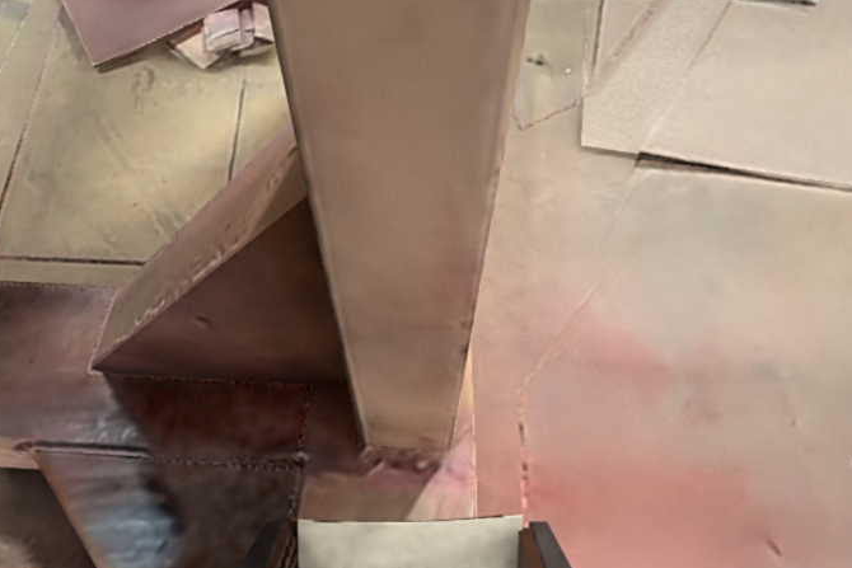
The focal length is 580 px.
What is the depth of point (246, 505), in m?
0.176
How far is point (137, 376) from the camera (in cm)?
19.5
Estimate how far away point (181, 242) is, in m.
0.171
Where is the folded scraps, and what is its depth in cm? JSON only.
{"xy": [243, 22], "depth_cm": 34.1}
